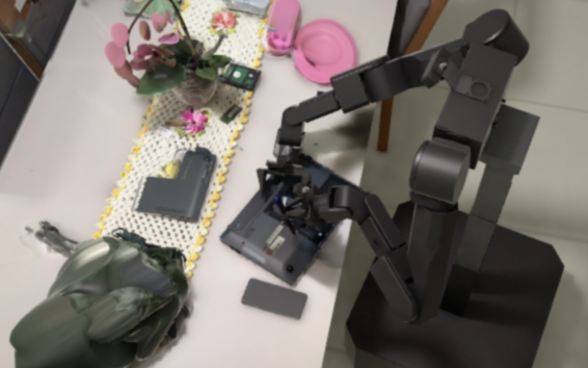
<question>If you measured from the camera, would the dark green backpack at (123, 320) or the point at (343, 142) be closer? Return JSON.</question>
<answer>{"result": "dark green backpack at (123, 320)"}</answer>
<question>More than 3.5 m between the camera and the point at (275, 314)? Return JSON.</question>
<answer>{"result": false}</answer>
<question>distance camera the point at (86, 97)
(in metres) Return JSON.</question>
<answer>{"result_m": 2.7}</answer>
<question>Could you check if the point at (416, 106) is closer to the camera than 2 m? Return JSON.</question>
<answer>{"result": false}</answer>
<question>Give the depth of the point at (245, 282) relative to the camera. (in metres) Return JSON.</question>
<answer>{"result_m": 2.3}</answer>
